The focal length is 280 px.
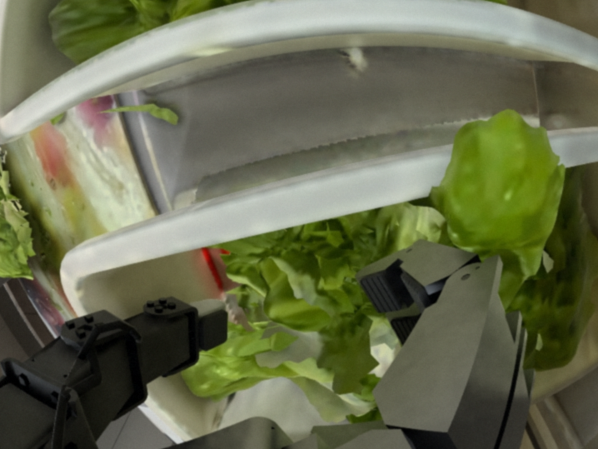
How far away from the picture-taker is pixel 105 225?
0.692 feet

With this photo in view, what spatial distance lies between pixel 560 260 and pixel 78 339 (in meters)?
0.214

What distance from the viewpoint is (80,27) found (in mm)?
89

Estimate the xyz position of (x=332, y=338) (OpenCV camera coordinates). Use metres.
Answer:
(0.018, 0.063, 0.146)

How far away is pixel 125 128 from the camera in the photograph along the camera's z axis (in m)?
0.183

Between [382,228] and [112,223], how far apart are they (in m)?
0.219

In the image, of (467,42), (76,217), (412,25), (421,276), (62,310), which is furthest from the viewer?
(62,310)

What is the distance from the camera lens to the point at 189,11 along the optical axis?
0.273 ft

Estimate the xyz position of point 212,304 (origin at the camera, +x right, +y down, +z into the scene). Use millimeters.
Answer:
(-45, 42, 140)

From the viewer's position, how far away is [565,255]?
104mm

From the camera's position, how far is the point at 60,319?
0.887 feet

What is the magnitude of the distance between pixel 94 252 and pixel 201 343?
0.067 meters

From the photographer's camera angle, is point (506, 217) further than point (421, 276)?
No

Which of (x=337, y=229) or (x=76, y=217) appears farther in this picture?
(x=76, y=217)

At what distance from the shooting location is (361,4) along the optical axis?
57mm

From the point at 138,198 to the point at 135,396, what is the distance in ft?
0.512

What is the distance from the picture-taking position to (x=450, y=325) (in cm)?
5.4

